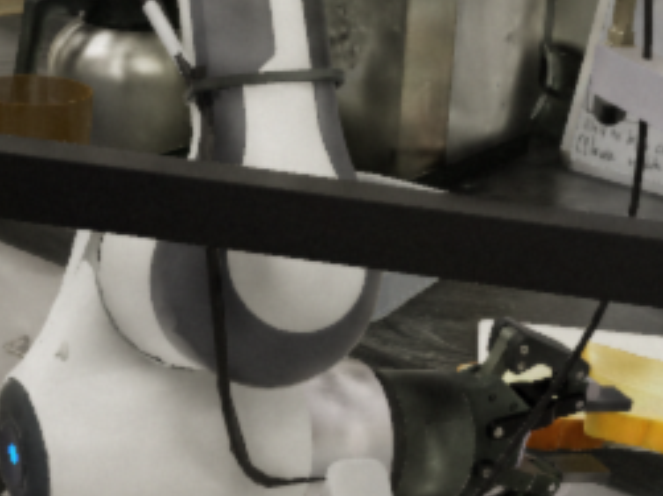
Q1. Of the spot at pixel [606, 59] and the spot at pixel [542, 249], which has the smaller depth?
A1. The spot at pixel [542, 249], I think.

Q2. Of the spot at pixel [357, 412] and the spot at pixel [611, 204], which has the smaller depth?
A2. The spot at pixel [357, 412], I think.

Q3. Of the spot at pixel [479, 120] and the spot at pixel [136, 267], which has the smaller depth?
A3. The spot at pixel [136, 267], I think.

Q4. distance from camera to the spot at pixel [35, 352]? A rough figure will do.
A4. Looks like 0.66m.

Q5. What is the direct line distance between the spot at pixel [479, 120] and the spot at pixel [611, 204]? A rough figure will do.
A5. They're about 0.16m apart.

